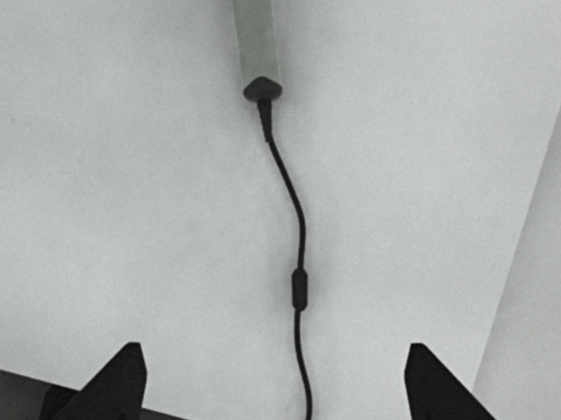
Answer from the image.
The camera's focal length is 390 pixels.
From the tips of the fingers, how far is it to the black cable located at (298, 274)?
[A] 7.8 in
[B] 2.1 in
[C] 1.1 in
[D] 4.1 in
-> A
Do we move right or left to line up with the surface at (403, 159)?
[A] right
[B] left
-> A
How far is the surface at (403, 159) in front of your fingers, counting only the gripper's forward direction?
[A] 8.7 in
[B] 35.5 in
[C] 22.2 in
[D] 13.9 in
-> A
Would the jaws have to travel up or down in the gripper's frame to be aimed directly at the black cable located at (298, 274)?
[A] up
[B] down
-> B
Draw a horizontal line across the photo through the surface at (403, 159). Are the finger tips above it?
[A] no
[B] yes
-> A
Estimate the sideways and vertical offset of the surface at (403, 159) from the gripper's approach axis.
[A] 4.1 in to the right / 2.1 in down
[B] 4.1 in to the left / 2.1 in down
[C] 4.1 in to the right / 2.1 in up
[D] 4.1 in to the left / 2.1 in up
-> A
